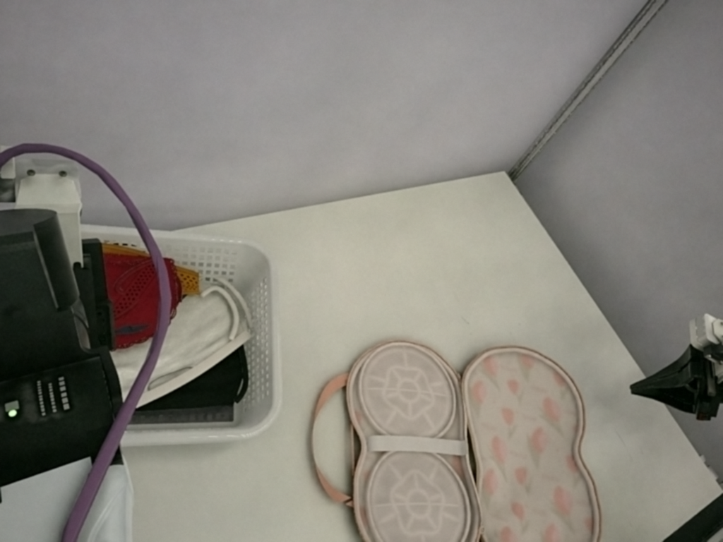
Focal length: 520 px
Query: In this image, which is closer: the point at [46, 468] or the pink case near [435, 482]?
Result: point at [46, 468]
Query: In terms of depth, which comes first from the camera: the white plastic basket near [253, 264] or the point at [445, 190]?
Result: white plastic basket near [253, 264]
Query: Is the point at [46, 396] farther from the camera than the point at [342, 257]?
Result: No.
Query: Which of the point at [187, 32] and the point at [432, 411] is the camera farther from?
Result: point at [432, 411]
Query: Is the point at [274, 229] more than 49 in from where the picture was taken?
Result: No.
